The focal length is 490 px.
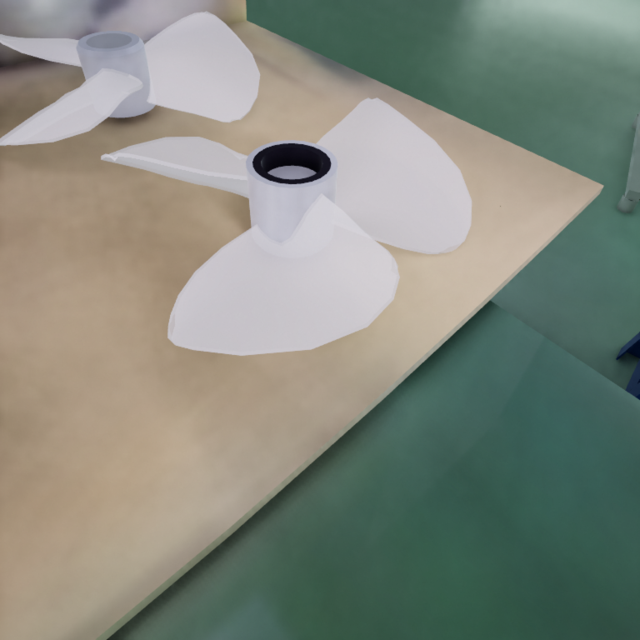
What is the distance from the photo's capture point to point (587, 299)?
1.297 metres

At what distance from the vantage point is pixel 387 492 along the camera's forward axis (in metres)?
0.127

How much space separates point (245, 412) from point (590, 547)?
0.302 ft

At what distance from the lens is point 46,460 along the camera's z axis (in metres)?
0.119

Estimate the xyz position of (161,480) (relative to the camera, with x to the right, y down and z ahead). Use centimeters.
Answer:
(-3.8, 3.8, 11.6)

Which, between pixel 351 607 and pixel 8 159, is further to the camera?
pixel 8 159

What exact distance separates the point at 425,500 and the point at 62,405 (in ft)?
0.324

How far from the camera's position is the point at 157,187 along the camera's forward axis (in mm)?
203

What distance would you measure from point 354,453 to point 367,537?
2.2 cm

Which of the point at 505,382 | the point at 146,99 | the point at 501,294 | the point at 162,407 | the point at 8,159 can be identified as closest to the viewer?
the point at 162,407

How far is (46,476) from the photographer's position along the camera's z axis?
11.6cm

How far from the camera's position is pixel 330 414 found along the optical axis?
0.130 meters

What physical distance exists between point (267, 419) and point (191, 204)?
0.346 ft

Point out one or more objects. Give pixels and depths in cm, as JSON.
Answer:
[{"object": "white fan blade", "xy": [195, 68], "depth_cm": 24.2}]

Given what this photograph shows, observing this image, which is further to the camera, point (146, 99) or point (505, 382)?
point (146, 99)

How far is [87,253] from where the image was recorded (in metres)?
0.173

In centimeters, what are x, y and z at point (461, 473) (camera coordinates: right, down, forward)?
(3.8, 4.1, 13.1)

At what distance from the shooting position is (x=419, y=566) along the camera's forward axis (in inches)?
4.53
